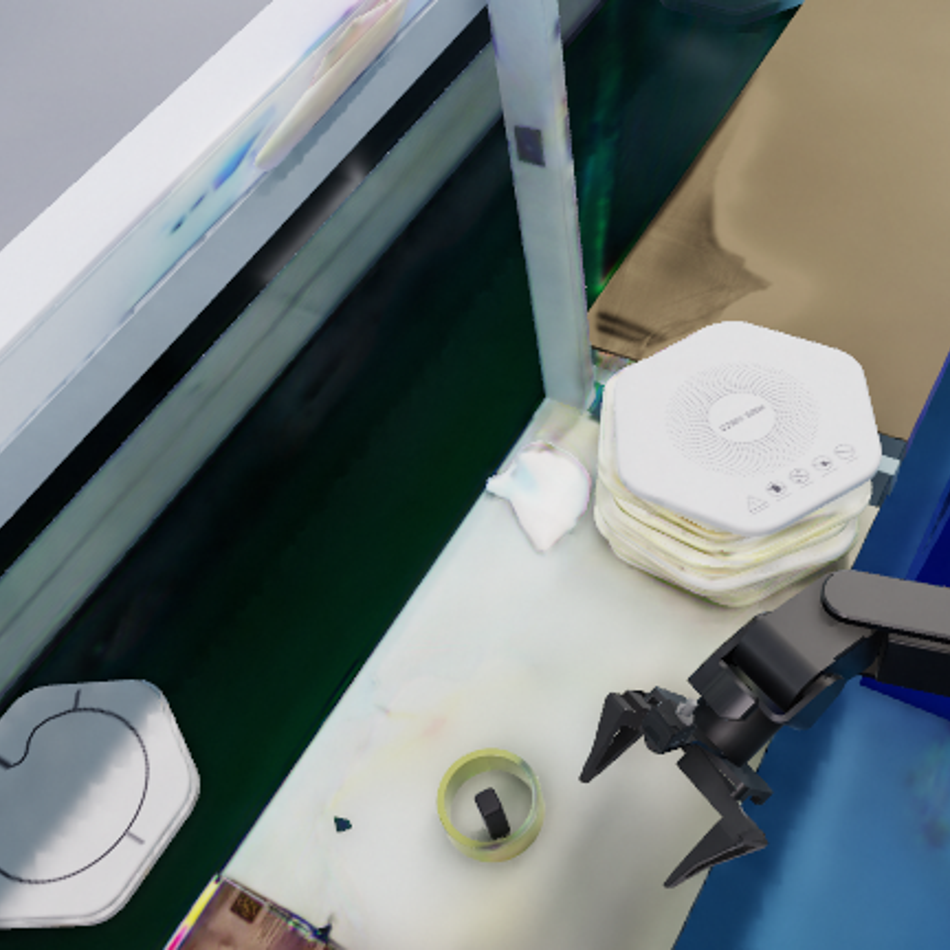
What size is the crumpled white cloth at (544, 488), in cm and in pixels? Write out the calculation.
Actual size ≈ 9.5 cm
Opposite edges: (517, 457), (575, 524)
Apparent size = √((575 − 517)² + (524 − 457)²) = 89 px
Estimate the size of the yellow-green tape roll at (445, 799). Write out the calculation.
Actual size ≈ 9.4 cm
Opposite edges: (466, 754), (516, 855)
Apparent size = √((516 − 466)² + (855 − 754)²) = 113 px
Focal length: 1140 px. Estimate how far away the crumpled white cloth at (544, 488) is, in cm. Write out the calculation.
Distance = focal length × actual size ÷ apparent size = 1140 × 9.5 ÷ 89 = 121.7 cm
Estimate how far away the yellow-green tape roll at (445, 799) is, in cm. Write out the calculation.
Distance = focal length × actual size ÷ apparent size = 1140 × 9.4 ÷ 113 = 94.8 cm
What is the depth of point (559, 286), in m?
1.121
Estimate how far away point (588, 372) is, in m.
1.220
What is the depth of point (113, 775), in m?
1.082
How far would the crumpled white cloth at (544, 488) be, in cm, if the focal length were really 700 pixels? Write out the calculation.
Distance = focal length × actual size ÷ apparent size = 700 × 9.5 ÷ 89 = 74.7 cm
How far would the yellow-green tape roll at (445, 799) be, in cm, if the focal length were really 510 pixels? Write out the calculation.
Distance = focal length × actual size ÷ apparent size = 510 × 9.4 ÷ 113 = 42.4 cm
